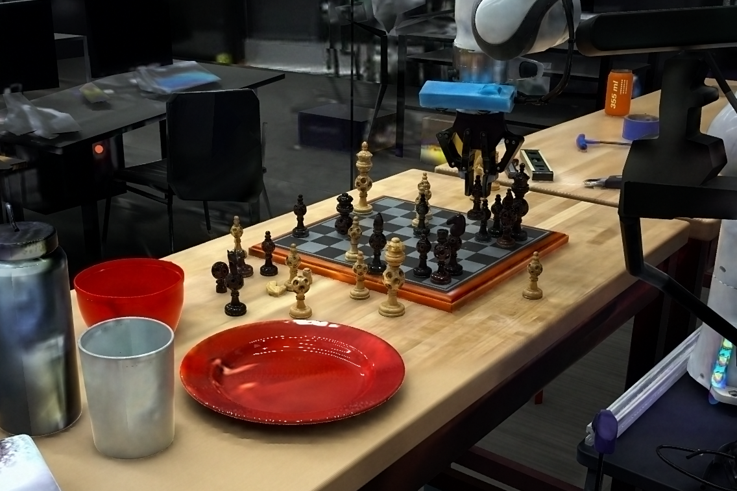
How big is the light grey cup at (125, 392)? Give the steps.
Real size ~ 14.6 cm
Edges: (125, 317), (125, 459)
Apparent size = 459 - 317 = 142 px
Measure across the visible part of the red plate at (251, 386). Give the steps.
Real size ~ 25.6 cm
Edges: (179, 372), (405, 372)
Apparent size = 405 - 179 = 226 px
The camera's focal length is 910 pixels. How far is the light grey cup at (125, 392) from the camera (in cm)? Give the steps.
Distance = focal length * real size / apparent size = 910 * 14.6 / 142 = 93.6 cm
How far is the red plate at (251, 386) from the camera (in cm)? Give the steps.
Distance = focal length * real size / apparent size = 910 * 25.6 / 226 = 103.1 cm
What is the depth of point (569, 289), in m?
1.332
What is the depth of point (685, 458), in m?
1.082
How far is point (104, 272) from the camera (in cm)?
120.5
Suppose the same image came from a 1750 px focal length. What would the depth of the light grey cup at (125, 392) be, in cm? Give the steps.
Distance = focal length * real size / apparent size = 1750 * 14.6 / 142 = 179.9 cm
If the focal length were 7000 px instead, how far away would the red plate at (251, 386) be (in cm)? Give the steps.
Distance = focal length * real size / apparent size = 7000 * 25.6 / 226 = 792.9 cm
